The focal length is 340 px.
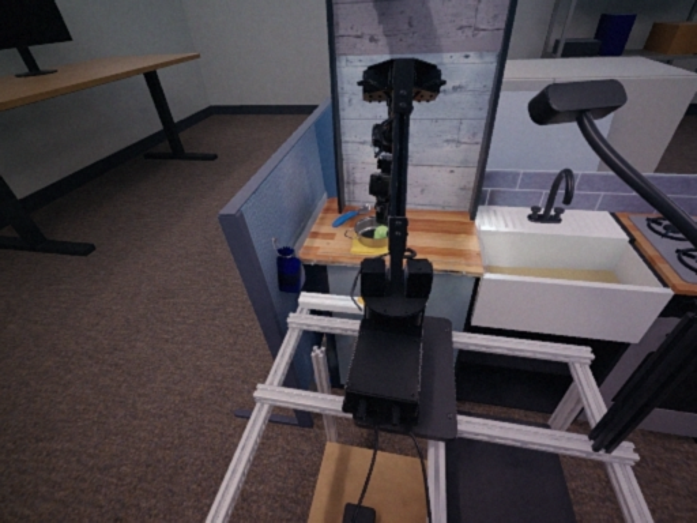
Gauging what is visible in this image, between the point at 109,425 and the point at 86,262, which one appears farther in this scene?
the point at 86,262

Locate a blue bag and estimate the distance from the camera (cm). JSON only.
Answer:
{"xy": [286, 275], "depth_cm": 71.3}

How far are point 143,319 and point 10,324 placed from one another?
21.61 inches

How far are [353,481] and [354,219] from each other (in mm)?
587

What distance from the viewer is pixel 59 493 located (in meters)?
0.872

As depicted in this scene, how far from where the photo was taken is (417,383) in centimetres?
40.9

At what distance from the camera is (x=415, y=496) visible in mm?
683

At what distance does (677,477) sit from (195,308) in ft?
5.194

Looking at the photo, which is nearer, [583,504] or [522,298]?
[522,298]

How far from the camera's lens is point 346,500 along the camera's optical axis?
68.3cm

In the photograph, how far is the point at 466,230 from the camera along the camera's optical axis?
2.608 feet

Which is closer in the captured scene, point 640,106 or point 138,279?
point 640,106

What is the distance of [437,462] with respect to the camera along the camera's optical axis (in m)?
0.429

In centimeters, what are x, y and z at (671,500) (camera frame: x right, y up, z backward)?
(76.4, -56.4, -79.7)

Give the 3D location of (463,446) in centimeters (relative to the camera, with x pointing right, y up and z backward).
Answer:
(17.0, -27.3, -49.9)

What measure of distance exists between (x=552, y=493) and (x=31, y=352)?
5.413 ft

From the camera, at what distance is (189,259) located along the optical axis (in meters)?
1.665

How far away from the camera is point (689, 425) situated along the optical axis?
33.57 inches
